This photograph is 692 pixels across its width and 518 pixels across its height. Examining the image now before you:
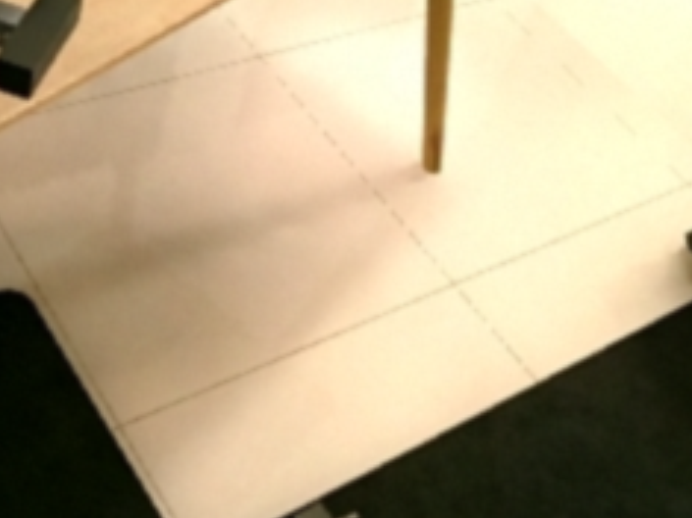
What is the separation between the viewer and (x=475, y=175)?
2.13m

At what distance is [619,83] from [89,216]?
116.9cm

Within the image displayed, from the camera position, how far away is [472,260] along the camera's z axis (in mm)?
1991

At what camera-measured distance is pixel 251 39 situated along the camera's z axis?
223.0 centimetres

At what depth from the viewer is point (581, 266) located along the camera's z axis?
2046 mm

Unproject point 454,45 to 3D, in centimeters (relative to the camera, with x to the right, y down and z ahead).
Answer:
(22.2, -43.6, 237.8)

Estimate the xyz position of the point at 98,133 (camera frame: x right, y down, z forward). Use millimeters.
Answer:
(-416, -212, 1966)

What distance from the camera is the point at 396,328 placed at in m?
1.85

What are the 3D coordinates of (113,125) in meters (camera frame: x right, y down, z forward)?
(-0.396, -0.229, 1.988)

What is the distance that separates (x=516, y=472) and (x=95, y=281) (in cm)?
67.3

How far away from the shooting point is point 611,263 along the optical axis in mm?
2069

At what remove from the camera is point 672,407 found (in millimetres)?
1881

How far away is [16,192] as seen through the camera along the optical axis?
6.031 ft

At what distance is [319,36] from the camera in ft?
7.51
